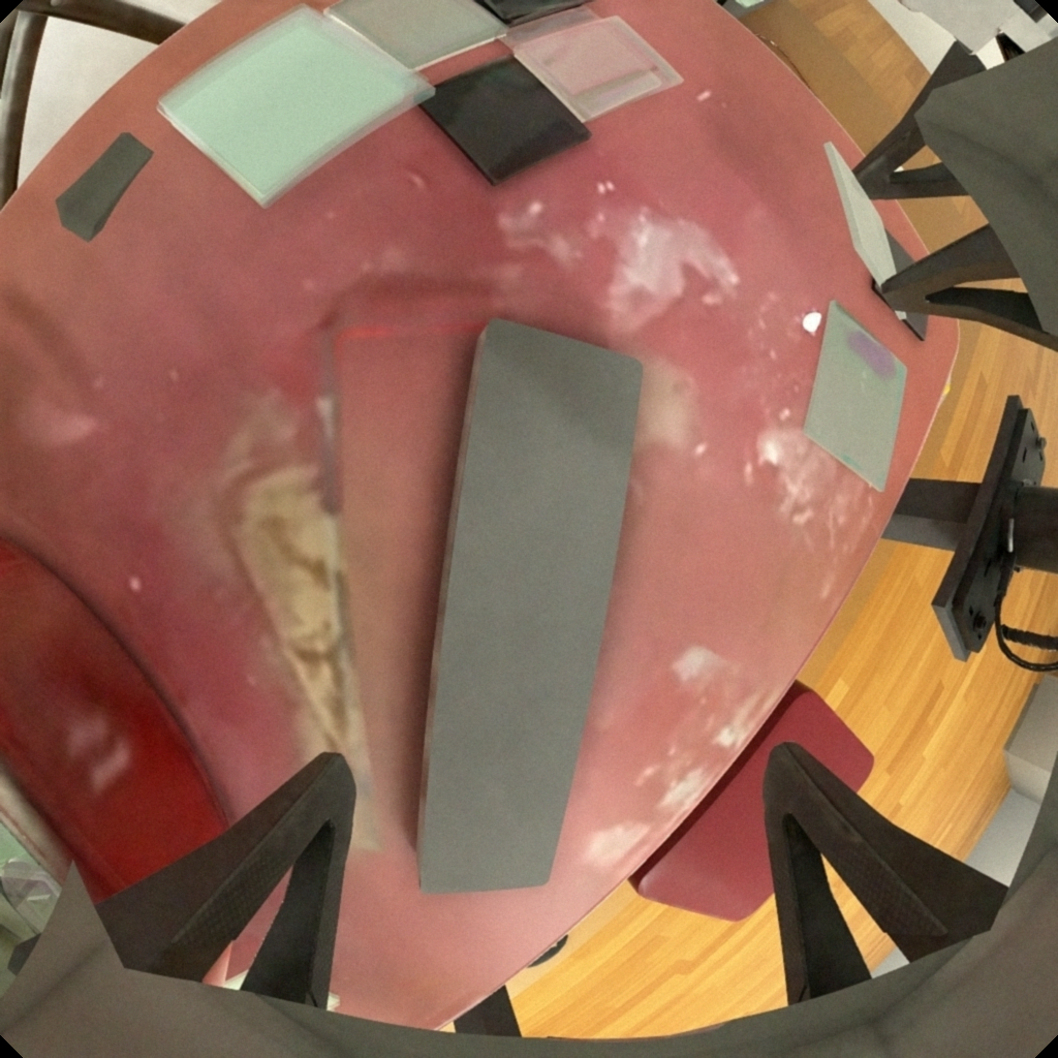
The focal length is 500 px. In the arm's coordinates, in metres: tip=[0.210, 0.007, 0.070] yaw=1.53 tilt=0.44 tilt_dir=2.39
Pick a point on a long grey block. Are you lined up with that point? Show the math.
Long grey block: at (480, 813)
Where the gripper would land: (500, 671)
Error right in the image: about -0.010 m
Error up in the image: about -0.056 m
Image right, in the arm's axes = (cos(yaw), sin(yaw)) = (cos(1.53), sin(1.53)) = (0.041, 0.999)
Image up, in the arm's axes = (-sin(yaw), cos(yaw)) = (-0.999, 0.041)
Move = error right * image right + error up * image up = -0.010 * (0.041, 0.999) + (-0.056) * (-0.999, 0.041) = (0.056, -0.012) m
New position = tip + move = (0.210, 0.007) + (0.056, -0.012) = (0.266, -0.005) m
Length of the move = sqrt(0.056^2 + (-0.012)^2) = 0.057 m
Lined up (within 0.02 m)? 0.057 >= 0.02, so no
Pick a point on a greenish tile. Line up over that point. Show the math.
Greenish tile: at (843, 418)
Where the gripper would land: (500, 671)
Error right in the image: about 0.171 m
Error up in the image: about 0.085 m
Image right, in the arm's axes = (cos(yaw), sin(yaw)) = (cos(1.53), sin(1.53)) = (0.041, 0.999)
Image up, in the arm's axes = (-sin(yaw), cos(yaw)) = (-0.999, 0.041)
Move = error right * image right + error up * image up = 0.171 * (0.041, 0.999) + 0.085 * (-0.999, 0.041) = (-0.078, 0.174) m
New position = tip + move = (0.210, 0.007) + (-0.078, 0.174) = (0.132, 0.181) m
Length of the move = sqrt((-0.078)^2 + 0.174^2) = 0.191 m
Already lined up (within 0.02 m)? 0.191 >= 0.02, so no
